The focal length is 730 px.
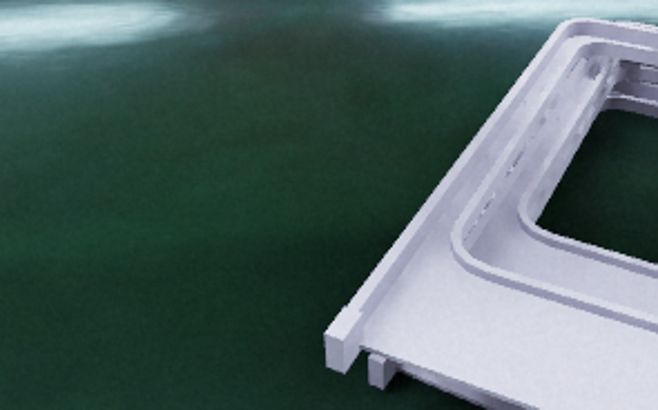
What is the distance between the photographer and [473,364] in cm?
7.7

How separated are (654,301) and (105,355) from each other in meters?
0.074

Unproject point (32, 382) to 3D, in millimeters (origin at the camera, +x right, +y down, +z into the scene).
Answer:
(-38, 23, 105)

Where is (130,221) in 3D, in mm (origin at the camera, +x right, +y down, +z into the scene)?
(-33, 3, 132)

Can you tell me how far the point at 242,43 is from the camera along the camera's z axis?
19.0 cm

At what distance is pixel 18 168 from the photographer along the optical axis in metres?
0.147

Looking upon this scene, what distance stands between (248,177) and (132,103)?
4.1cm

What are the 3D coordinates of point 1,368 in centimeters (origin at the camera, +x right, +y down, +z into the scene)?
(-4.3, 2.2, 10.8)

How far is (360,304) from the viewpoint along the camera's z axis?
8.0cm

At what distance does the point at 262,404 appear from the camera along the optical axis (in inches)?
3.89

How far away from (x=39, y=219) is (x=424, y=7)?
4.74 inches

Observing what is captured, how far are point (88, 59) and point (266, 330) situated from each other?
4.14 inches

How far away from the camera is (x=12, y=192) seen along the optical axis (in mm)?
141

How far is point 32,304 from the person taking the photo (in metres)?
0.117

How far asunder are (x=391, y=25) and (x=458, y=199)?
0.354 ft

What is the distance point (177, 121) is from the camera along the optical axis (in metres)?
0.159

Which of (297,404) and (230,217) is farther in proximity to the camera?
(230,217)

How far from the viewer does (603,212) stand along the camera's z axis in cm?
12.6

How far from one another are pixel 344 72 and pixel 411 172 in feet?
0.149
